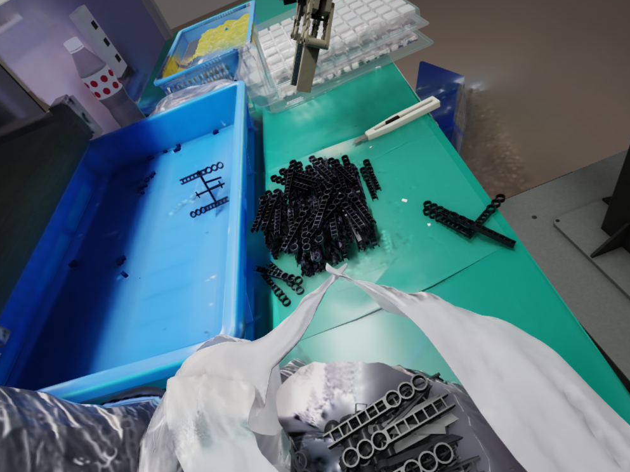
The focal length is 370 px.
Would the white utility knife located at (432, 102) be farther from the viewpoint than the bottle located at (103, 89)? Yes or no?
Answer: No.
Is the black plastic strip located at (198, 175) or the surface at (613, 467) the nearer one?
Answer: surface at (613, 467)
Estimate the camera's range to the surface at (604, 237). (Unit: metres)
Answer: 0.815
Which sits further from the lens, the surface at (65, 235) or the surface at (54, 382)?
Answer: surface at (65, 235)
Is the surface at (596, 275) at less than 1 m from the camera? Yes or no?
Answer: Yes.
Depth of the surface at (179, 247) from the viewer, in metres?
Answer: 0.538
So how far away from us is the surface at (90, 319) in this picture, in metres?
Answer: 0.500
